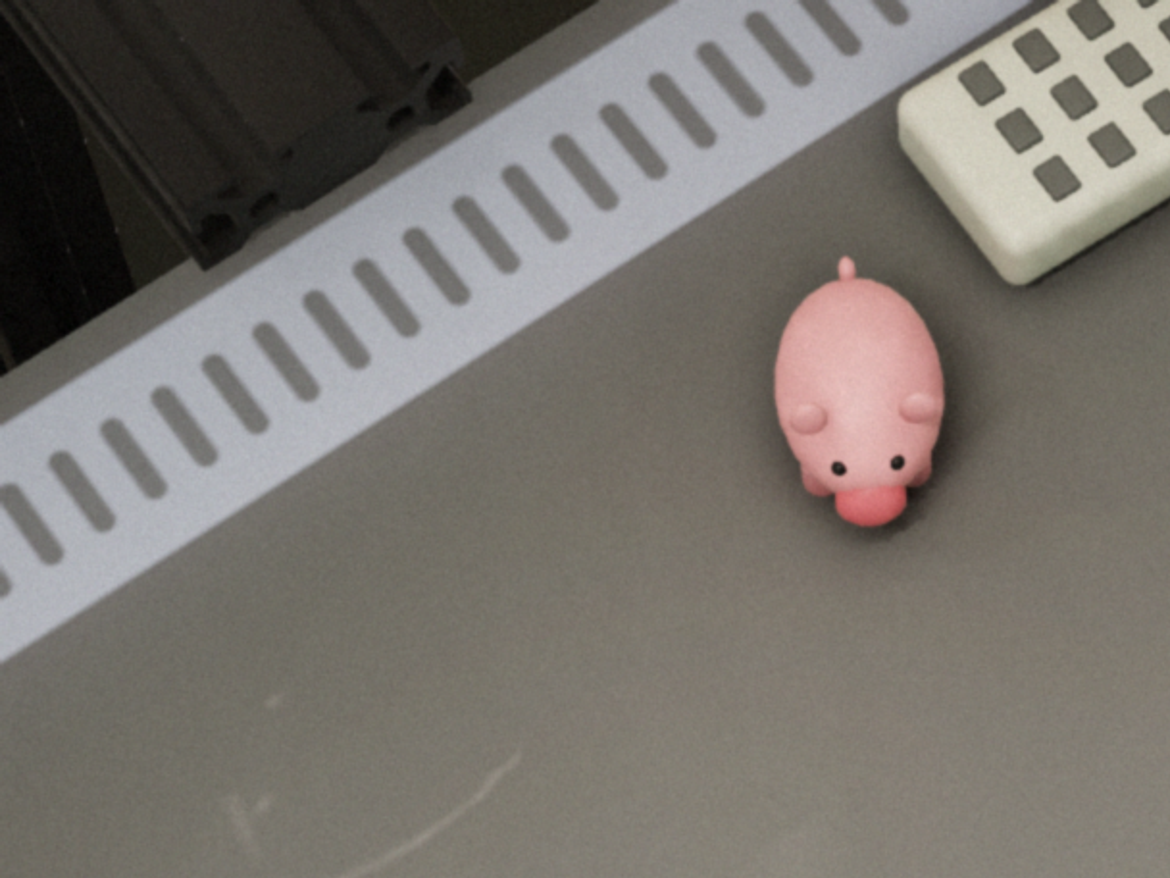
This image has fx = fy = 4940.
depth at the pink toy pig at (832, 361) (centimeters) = 86.2
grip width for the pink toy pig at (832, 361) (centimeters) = 3.3
